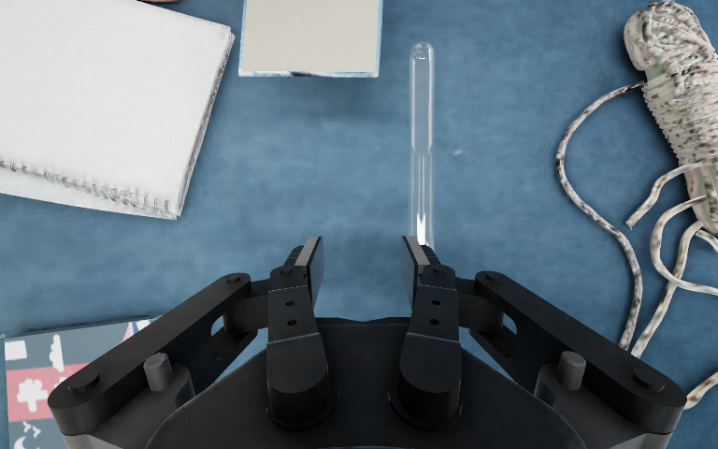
In the plane normal to the approach direction, the tool must move to align with the glass test tube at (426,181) by 0.048 meters to the right and 0.026 meters up.
The horizontal offset in the image from the tool tip to the spot at (15,369) is 0.258 meters to the left.
Aligning the fingers with the spot at (15,369), as seen in the wrist camera, takes a vertical move of 0.108 meters down.
Lining the jaws up with the spot at (356,34) requires a translation of 0.003 meters to the left and 0.109 meters up.
The lateral offset of the spot at (196,64) from the gripper fingertips is 0.128 meters to the left.
To be level with the glass test tube, the gripper must still advance 0.076 meters.
